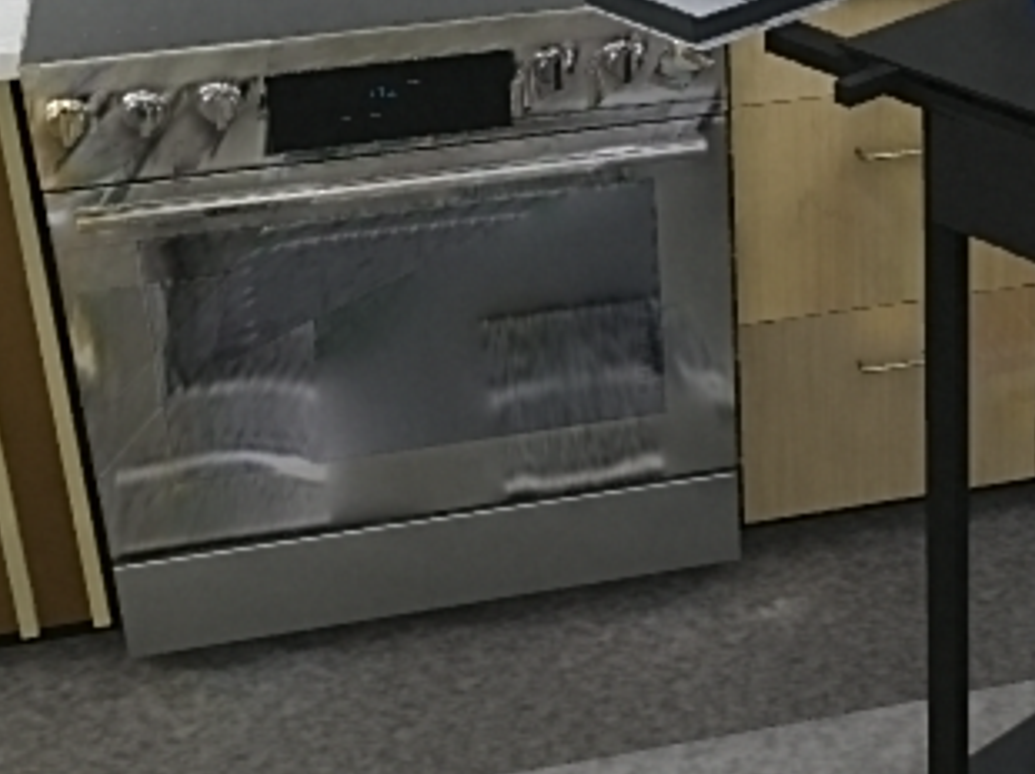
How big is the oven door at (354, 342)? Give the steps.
Real size: about 80.3 cm
Endpoints: (77, 375), (730, 299)
Size in pixels = sqrt((730 - 77)^2 + (375 - 299)^2) = 657 px
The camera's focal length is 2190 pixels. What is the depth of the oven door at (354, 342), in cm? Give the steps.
Depth = focal length * real size / size in pixels = 2190 * 80.3 / 657 = 267.7 cm
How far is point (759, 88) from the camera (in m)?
2.764
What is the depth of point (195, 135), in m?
2.532
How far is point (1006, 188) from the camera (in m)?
1.884
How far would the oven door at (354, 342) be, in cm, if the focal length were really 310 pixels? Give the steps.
Depth = focal length * real size / size in pixels = 310 * 80.3 / 657 = 37.9 cm
